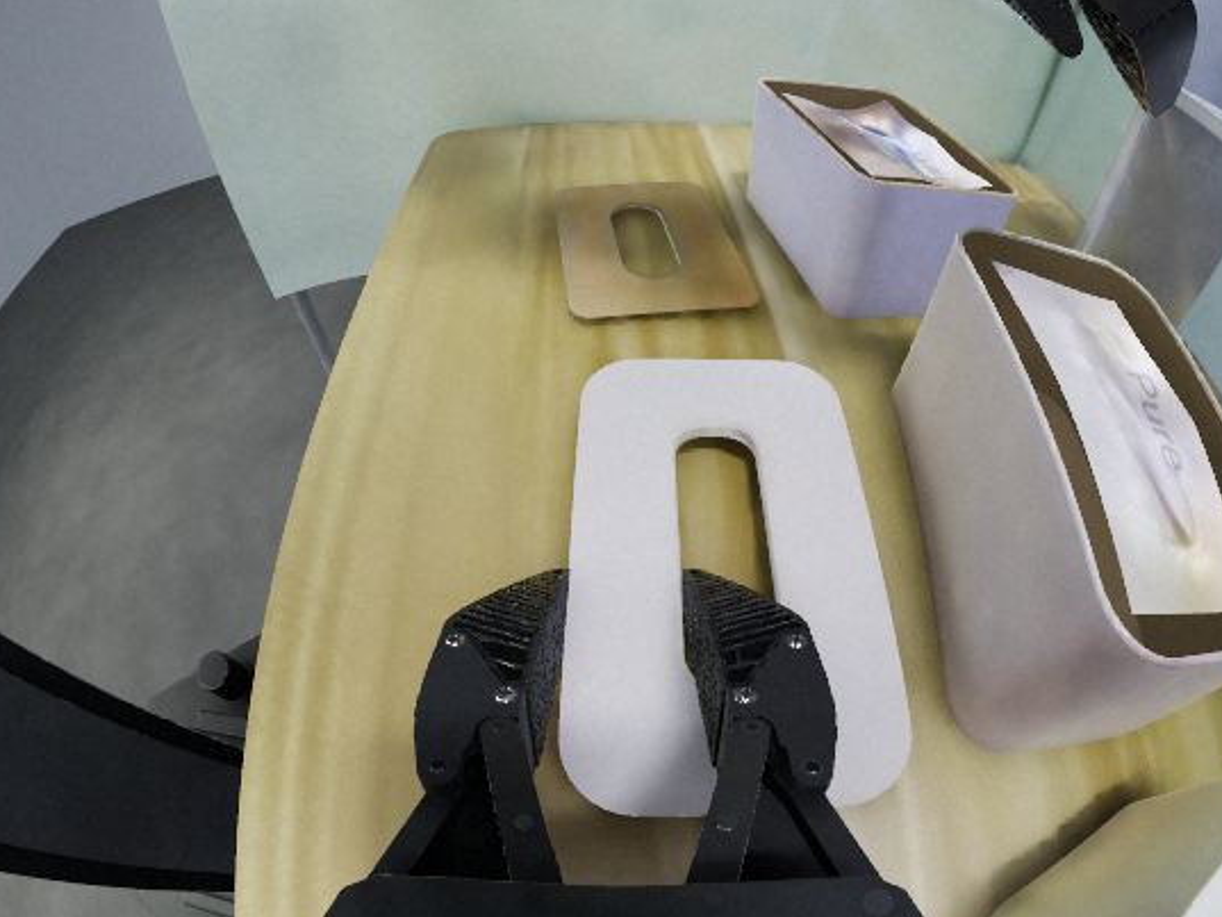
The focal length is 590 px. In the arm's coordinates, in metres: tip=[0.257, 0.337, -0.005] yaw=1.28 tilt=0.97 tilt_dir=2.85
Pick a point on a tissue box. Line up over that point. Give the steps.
Tissue box: at (854, 237)
Where the gripper would land: (626, 593)
Offset right in the image ≈ 0.105 m
Offset up in the image ≈ 0.147 m
Image right, in the arm's axes = (cos(yaw), sin(yaw)) = (cos(1.28), sin(1.28)) = (0.287, 0.958)
Image up, in the arm's axes = (-sin(yaw), cos(yaw)) = (-0.958, 0.287)
Move = offset right × image right + offset up × image up = 0.105 × (0.287, 0.958) + 0.147 × (-0.958, 0.287) = (-0.111, 0.143) m
Goal = tip + move = (0.257, 0.337) + (-0.111, 0.143) = (0.146, 0.480) m
Length of the move = √((-0.111)² + 0.143²) = 0.181 m
Already lined up (within 0.02 m)? 0.181 ≥ 0.02, so no
